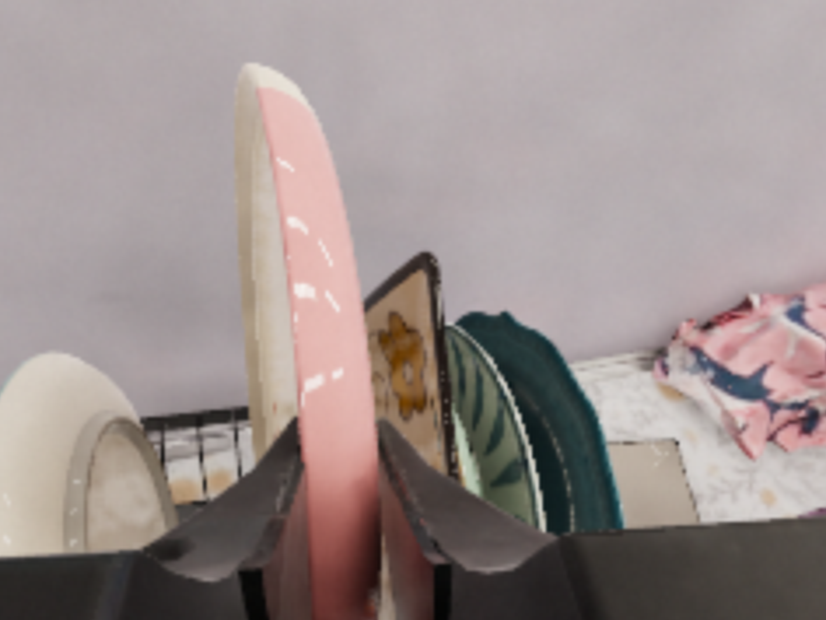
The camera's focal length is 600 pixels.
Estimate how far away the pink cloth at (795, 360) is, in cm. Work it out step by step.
Physical span ~ 19.3 cm
Opposite edges: (779, 294), (818, 447)
Span in pixels = sqrt((818 - 779)**2 + (447 - 294)**2) = 158 px
Distance from the camera = focal length * physical span / span in pixels = 600 * 19.3 / 158 = 73.3 cm
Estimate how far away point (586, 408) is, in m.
0.25
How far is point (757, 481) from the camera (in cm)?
72.2
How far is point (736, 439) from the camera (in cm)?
73.4
